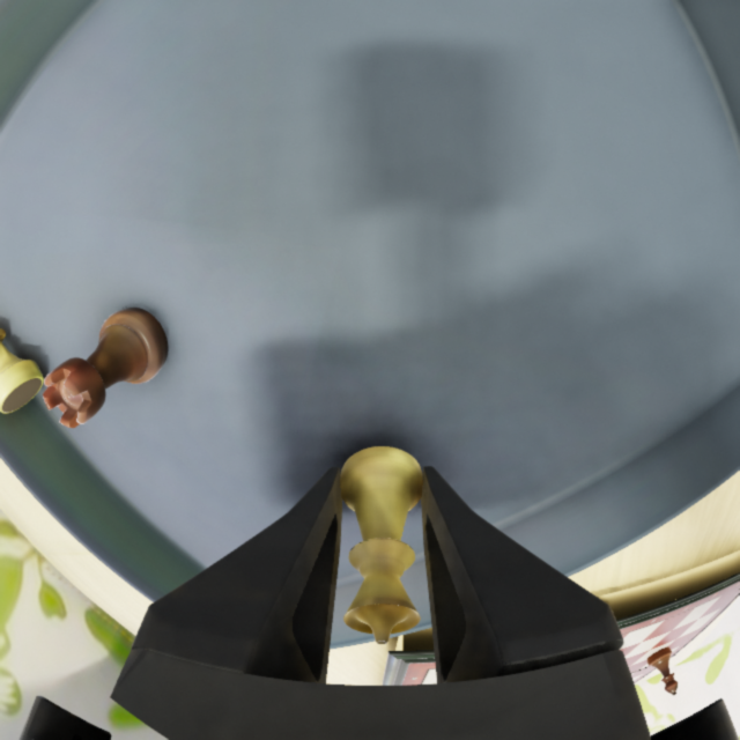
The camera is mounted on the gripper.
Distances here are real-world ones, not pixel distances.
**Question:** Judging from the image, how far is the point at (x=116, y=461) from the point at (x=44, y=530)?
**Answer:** 13.5 centimetres

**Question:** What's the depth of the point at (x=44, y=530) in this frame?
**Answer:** 17.2 centimetres

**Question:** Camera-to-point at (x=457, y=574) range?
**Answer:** 6.3 centimetres

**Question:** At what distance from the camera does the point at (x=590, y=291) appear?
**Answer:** 10.0 centimetres

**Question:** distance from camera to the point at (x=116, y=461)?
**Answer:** 13.4 centimetres

